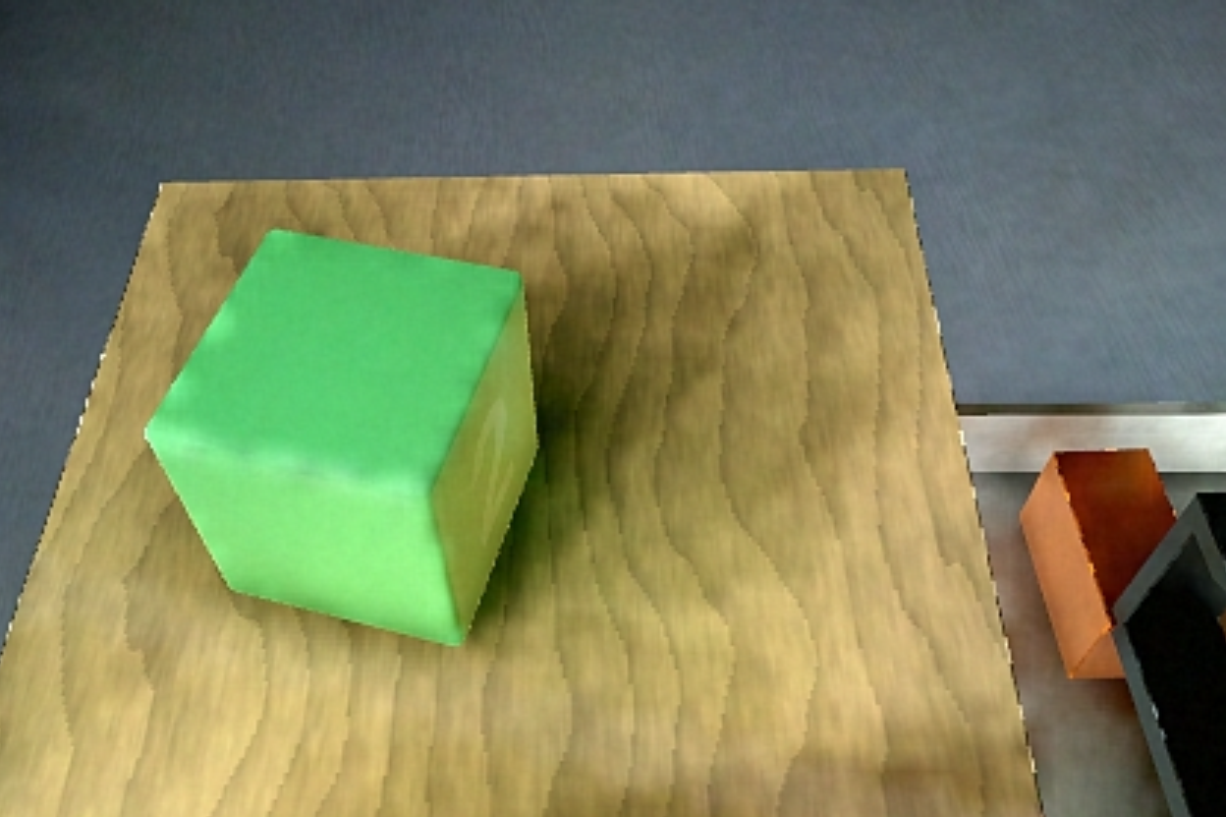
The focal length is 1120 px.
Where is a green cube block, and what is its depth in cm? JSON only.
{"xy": [393, 461], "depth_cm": 10.2}
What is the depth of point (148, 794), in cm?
11.7
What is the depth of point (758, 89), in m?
0.29
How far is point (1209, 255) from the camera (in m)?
0.25
